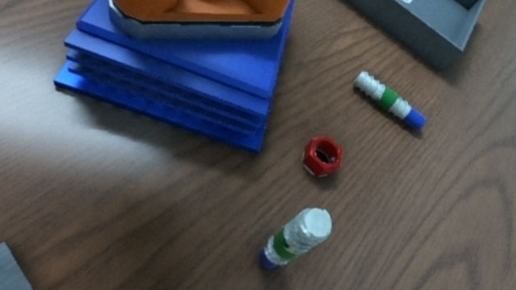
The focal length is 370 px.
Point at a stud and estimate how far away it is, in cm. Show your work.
Pixel: (283, 246)
Edges: (286, 224), (303, 252)
Apparent size = √((303 - 286)² + (252 - 224)²) = 33 px
Actual size ≈ 1.9 cm
Distance = focal length · actual size / apparent size = 370 · 1.9 / 33 = 21.3 cm
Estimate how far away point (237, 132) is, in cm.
31.1
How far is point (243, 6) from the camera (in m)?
0.282
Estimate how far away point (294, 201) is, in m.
0.304
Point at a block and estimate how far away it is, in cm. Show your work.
Pixel: (209, 95)
Edges: (76, 21), (279, 68)
Apparent size = √((279 - 76)² + (68 - 21)²) = 208 px
Actual size ≈ 14.7 cm
Distance = focal length · actual size / apparent size = 370 · 14.7 / 208 = 26.1 cm
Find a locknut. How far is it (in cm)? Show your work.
Pixel: (327, 146)
Edges: (307, 143), (335, 170)
Apparent size = √((335 - 307)² + (170 - 143)²) = 39 px
Actual size ≈ 3.4 cm
Distance = focal length · actual size / apparent size = 370 · 3.4 / 39 = 32.3 cm
